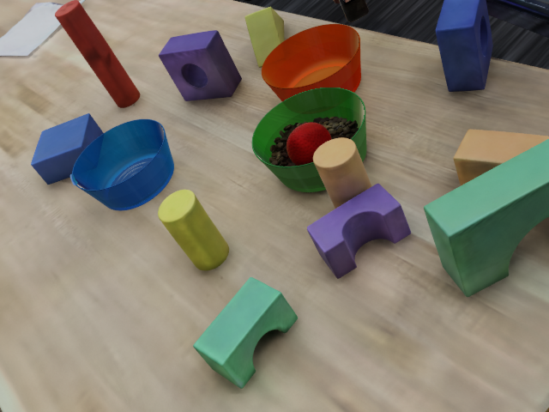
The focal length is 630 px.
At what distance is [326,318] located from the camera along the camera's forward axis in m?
0.519

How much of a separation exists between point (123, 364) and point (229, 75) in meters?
0.400

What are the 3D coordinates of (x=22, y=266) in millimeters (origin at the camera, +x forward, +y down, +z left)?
(725, 70, 291)

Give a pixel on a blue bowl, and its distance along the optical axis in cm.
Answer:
[117,156], 77.9 cm

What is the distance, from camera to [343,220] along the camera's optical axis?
1.752ft

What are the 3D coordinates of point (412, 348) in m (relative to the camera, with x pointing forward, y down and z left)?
(0.472, 0.107, -0.104)

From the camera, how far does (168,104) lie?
33.83 inches

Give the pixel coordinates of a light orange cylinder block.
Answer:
(339,184)

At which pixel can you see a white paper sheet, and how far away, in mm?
(27,40), 1223 mm

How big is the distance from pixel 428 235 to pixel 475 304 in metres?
0.082

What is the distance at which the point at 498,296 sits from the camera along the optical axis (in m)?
0.475

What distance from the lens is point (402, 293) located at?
1.667ft

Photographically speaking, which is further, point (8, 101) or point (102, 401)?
point (8, 101)

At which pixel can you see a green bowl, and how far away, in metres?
(303,103), 0.674 metres

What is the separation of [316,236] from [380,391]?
139mm

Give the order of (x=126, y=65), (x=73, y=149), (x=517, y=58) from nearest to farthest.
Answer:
(x=73, y=149), (x=126, y=65), (x=517, y=58)

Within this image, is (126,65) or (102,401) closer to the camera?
(102,401)

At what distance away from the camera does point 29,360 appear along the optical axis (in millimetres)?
614

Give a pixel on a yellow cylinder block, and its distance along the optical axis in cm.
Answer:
[209, 253], 59.4 cm

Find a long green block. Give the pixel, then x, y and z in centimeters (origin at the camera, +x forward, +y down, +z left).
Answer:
(475, 236), at (44.3, 2.1, -14.2)

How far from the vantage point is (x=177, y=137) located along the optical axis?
0.793 meters

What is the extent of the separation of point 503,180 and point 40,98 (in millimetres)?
812

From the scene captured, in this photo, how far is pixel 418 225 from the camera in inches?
21.70
